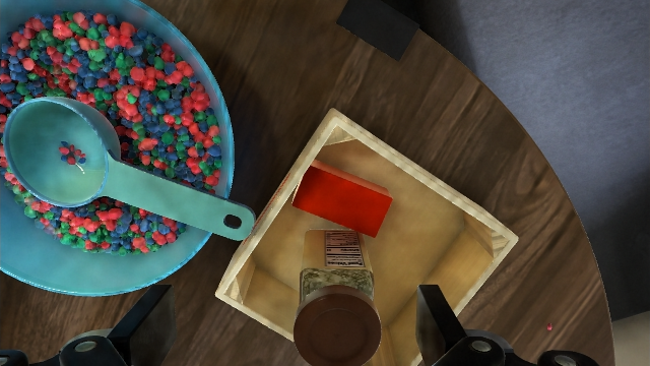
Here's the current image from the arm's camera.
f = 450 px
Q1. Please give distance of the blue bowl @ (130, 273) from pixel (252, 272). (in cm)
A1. 7.9 centimeters

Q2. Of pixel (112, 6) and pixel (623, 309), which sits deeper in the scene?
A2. Pixel (623, 309)

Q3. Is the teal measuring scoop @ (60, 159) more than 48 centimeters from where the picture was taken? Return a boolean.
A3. False

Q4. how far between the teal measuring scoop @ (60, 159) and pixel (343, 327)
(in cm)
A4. 19.7 centimeters

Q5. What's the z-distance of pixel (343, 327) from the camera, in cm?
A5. 22.9 centimeters

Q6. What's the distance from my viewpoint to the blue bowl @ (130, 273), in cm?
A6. 27.6 centimeters

